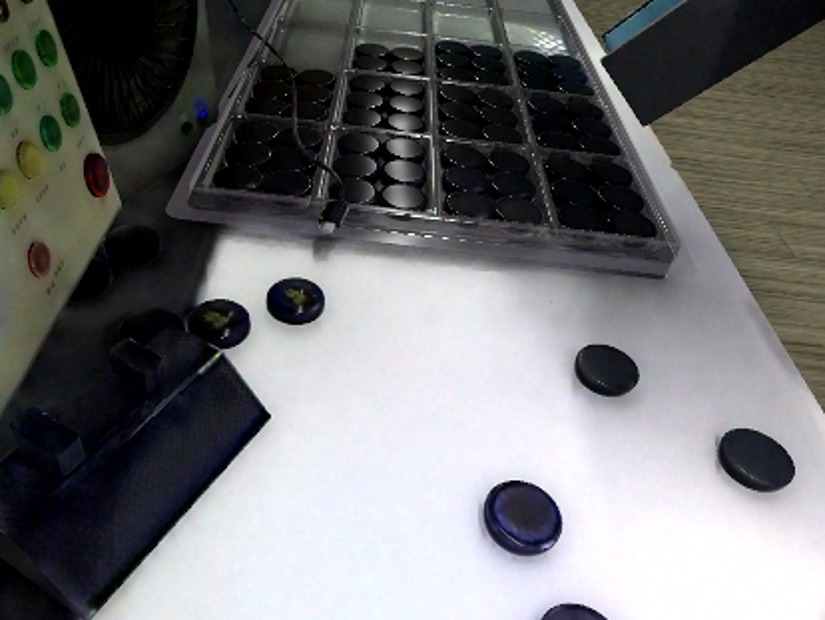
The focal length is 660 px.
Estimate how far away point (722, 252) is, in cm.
43.3
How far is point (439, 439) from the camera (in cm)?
30.0
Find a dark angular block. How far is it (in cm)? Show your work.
Location: (74, 529)
Opposite edges: (11, 566), (210, 343)
Apparent size = sqrt((210 - 11)^2 + (566 - 343)^2) = 299 px
Actual size ≈ 11.1 cm
Depth = focal length * actual size / apparent size = 660 * 11.1 / 299 = 24.5 cm
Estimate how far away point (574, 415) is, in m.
0.32
